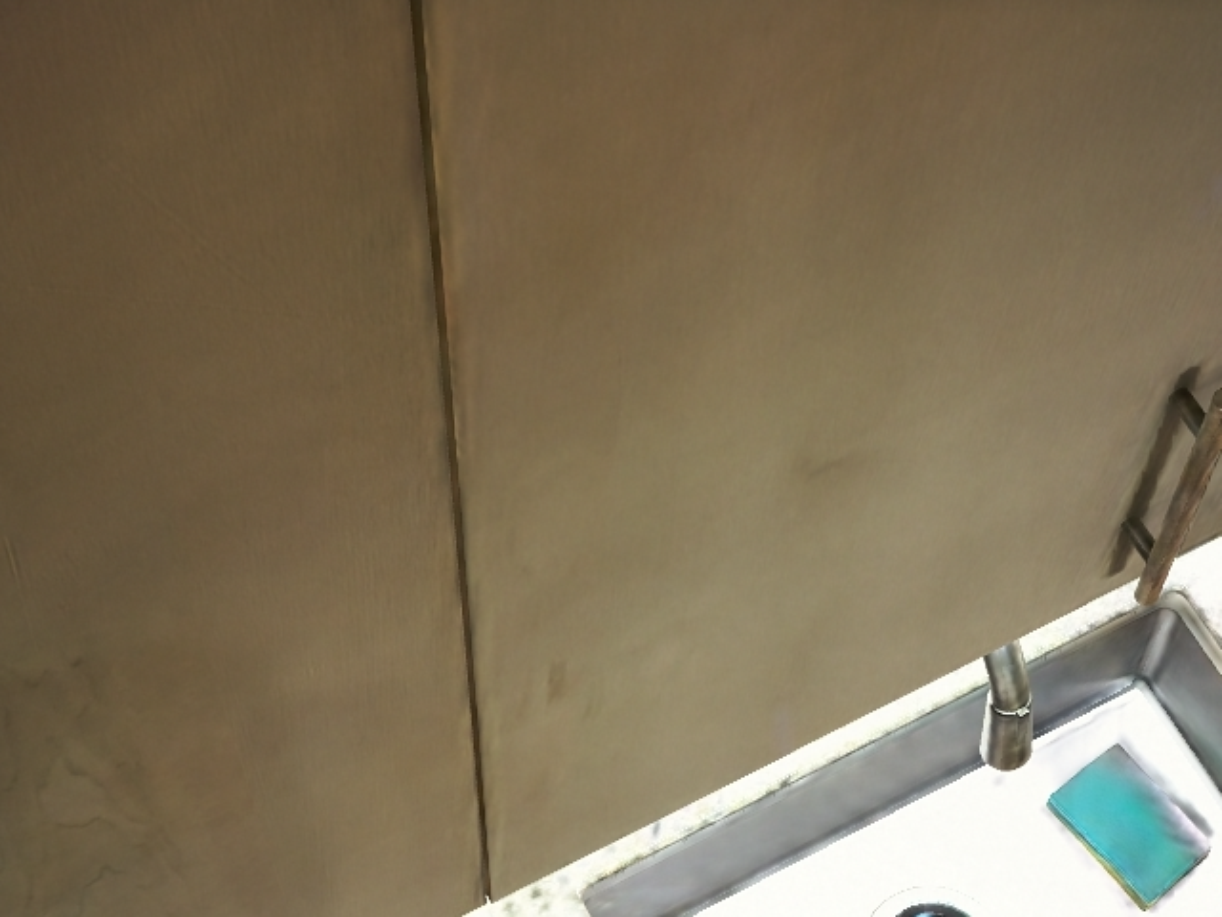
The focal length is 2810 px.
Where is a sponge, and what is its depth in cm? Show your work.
Position in the image: (1123, 826)
Opposite edges: (1080, 772), (1180, 880)
Span in pixels = √((1180 - 1080)² + (880 - 772)²) = 147 px
Actual span ≈ 11.2 cm
Distance = focal length · actual span / span in pixels = 2810 · 11.2 / 147 = 214.1 cm
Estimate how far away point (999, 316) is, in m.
1.115
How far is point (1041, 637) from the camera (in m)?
2.109
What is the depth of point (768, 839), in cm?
211.9
